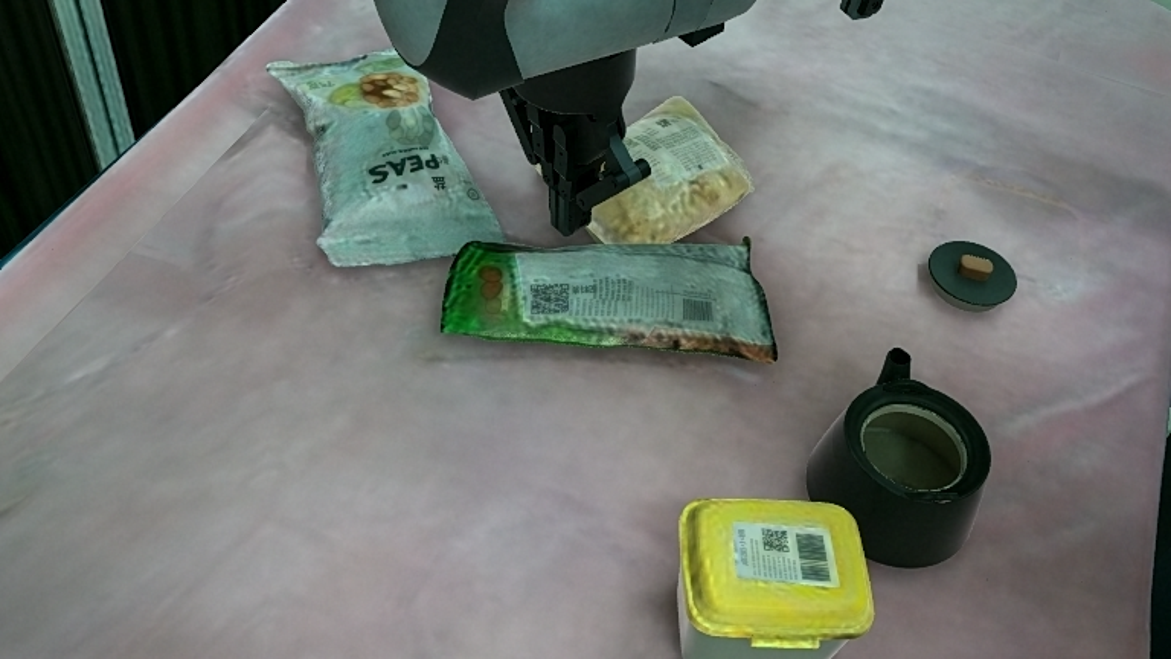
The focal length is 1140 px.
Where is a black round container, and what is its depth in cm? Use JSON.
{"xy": [912, 449], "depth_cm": 67.9}
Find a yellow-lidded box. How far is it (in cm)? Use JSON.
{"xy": [802, 552], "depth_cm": 54.0}
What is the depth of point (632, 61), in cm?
64.4
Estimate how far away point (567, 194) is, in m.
0.723
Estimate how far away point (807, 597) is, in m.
0.525
